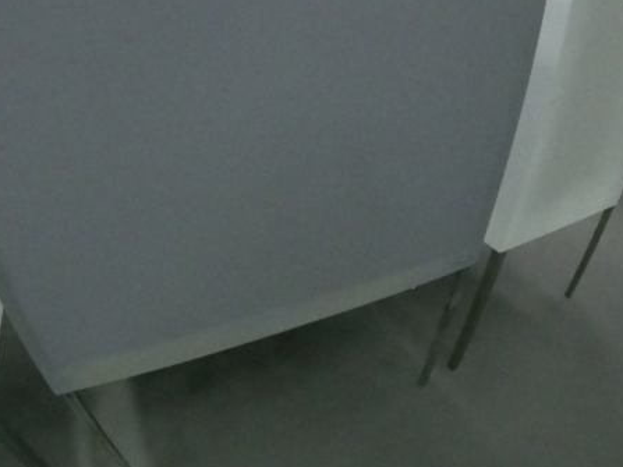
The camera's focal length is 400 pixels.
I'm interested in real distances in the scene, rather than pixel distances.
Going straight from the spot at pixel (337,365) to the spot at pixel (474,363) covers 0.65 meters.
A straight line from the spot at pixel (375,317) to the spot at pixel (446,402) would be 0.59 meters long.
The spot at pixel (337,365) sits 1.70 meters from the camera.
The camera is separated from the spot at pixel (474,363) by 1.71 meters.
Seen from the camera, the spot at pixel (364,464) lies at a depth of 1.29 meters.
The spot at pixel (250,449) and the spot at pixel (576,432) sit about 1.39 meters from each other.
